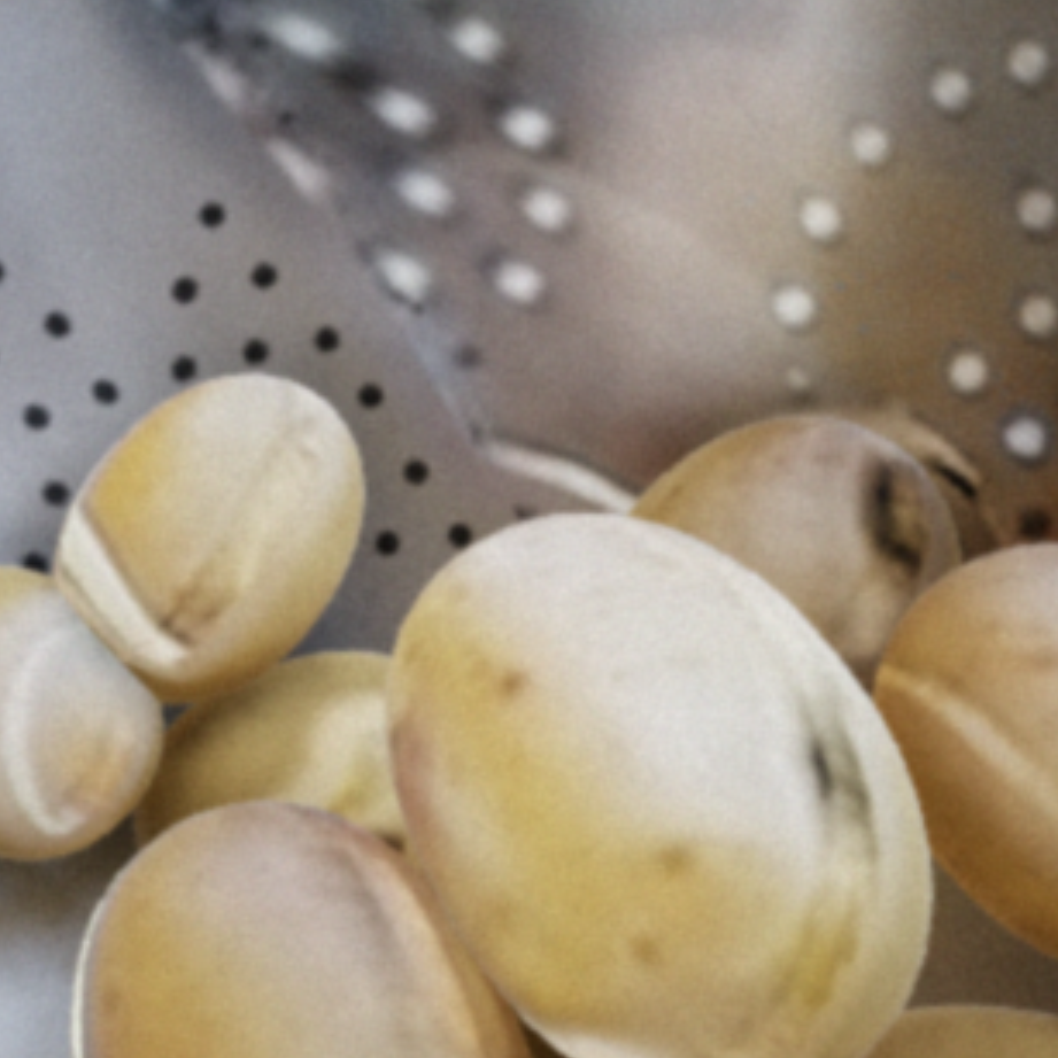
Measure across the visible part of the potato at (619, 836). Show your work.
Physical size ≈ 4.0 cm
Edge pixels: (468, 950), (844, 668)
Apparent size = √((844 - 468)² + (950 - 668)²) = 470 px
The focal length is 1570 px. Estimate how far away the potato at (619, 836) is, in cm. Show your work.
Depth = focal length · physical size / apparent size = 1570 · 4.0 / 470 = 13.4 cm
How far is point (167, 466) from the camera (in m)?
0.181
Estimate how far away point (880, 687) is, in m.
0.170
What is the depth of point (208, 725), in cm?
18.5
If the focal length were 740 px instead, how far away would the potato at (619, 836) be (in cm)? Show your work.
Depth = focal length · physical size / apparent size = 740 · 4.0 / 470 = 6.3 cm
